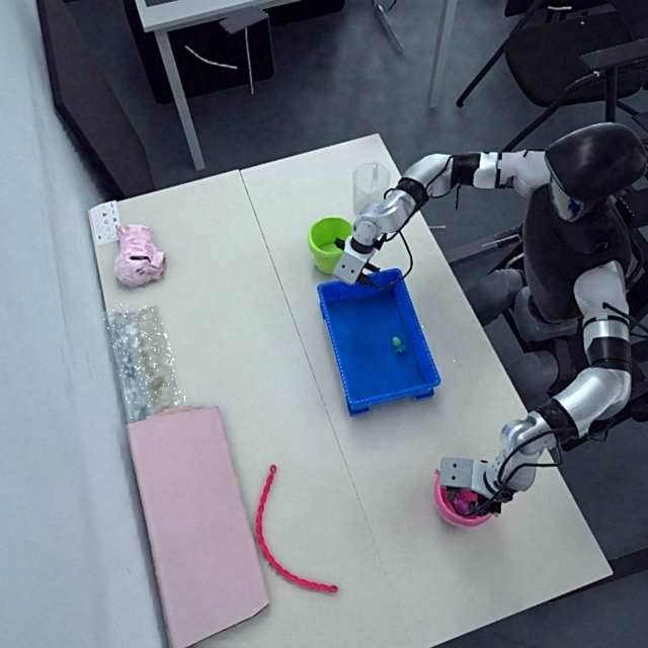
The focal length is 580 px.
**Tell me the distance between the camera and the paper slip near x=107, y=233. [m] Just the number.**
1.48

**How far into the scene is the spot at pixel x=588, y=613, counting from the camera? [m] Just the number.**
1.73

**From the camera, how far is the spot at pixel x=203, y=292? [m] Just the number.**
1.39

